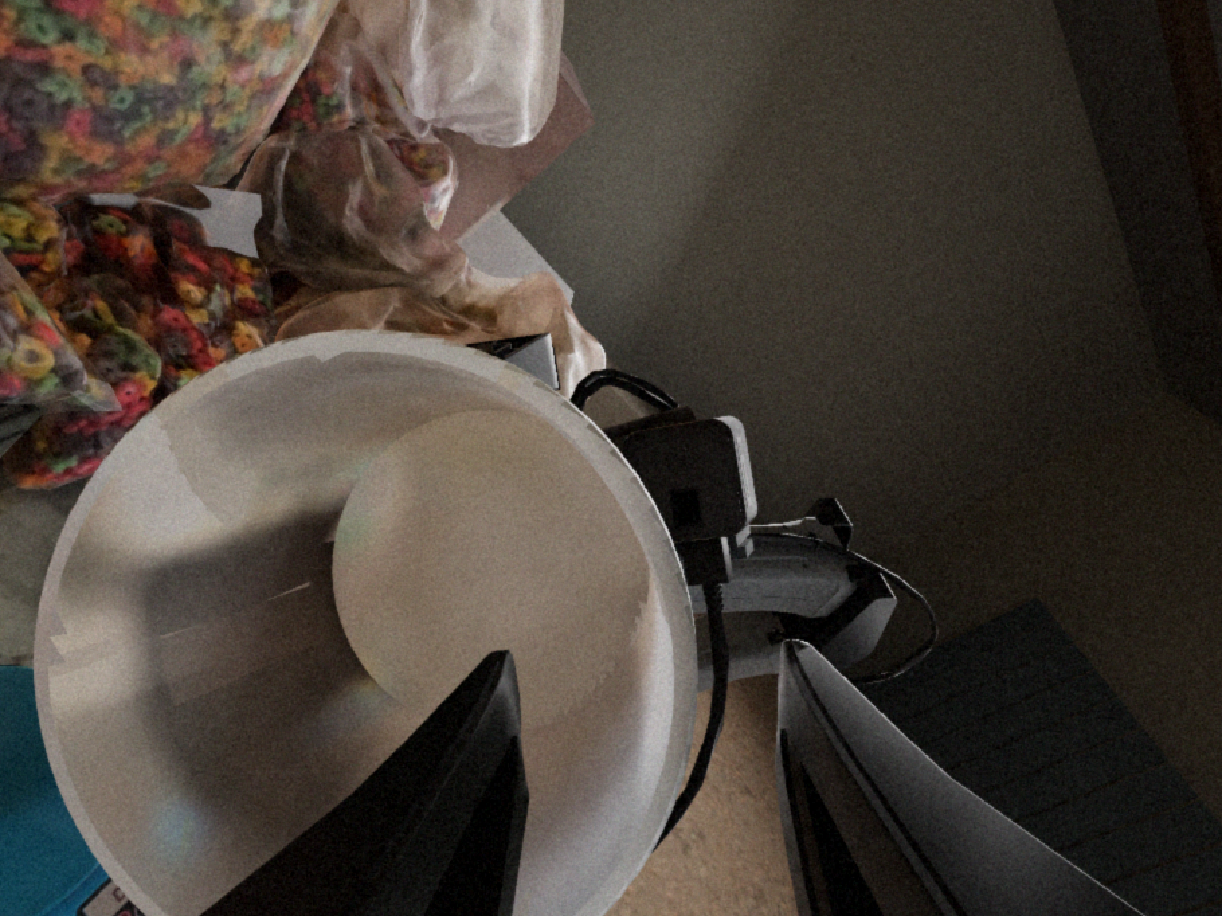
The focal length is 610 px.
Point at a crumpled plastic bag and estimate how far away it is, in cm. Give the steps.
Pixel: (310, 238)
Edge pixels: (254, 240), (424, 197)
Size in pixels = √((424 − 254)² + (240 − 197)²) = 175 px
Physical size ≈ 20.2 cm
Distance from the camera = focal length × physical size / size in pixels = 610 × 20.2 / 175 = 70.4 cm
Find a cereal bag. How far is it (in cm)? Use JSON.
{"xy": [190, 227], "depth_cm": 53.9}
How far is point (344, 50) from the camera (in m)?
0.629
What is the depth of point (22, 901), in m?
0.291
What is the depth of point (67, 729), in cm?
10.0
